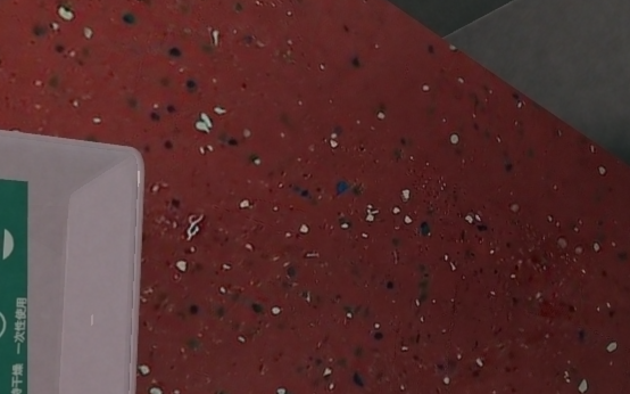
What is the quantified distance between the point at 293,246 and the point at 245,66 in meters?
0.054

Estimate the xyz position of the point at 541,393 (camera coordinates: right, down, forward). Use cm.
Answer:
(7.5, 6.5, 27.9)

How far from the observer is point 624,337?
29.7cm

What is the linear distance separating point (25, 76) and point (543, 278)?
0.174 m

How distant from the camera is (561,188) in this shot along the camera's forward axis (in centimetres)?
29.2

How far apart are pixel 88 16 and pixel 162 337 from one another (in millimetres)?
87

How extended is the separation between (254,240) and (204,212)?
0.054 feet

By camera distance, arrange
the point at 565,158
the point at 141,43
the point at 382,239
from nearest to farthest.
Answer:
the point at 141,43, the point at 382,239, the point at 565,158

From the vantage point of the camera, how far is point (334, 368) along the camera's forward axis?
0.248 metres

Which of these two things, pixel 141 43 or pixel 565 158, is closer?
pixel 141 43

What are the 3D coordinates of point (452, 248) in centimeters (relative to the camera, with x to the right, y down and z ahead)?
(4.4, 1.7, 27.0)

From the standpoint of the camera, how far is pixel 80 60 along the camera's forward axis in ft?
0.743

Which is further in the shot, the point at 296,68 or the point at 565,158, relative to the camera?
the point at 565,158

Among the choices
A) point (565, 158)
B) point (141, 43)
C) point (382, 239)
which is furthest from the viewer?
point (565, 158)

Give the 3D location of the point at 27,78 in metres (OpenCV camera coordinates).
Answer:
(-0.073, -0.030, 0.220)

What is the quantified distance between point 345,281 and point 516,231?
6.7cm

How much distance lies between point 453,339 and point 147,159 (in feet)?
0.362

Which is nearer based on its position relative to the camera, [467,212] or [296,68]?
[296,68]

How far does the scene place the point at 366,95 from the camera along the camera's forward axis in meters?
0.263

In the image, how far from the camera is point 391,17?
10.64 inches

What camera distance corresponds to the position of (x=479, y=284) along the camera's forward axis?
0.273 meters

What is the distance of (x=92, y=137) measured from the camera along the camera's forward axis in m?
0.226

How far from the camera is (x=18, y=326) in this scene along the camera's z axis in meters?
0.146
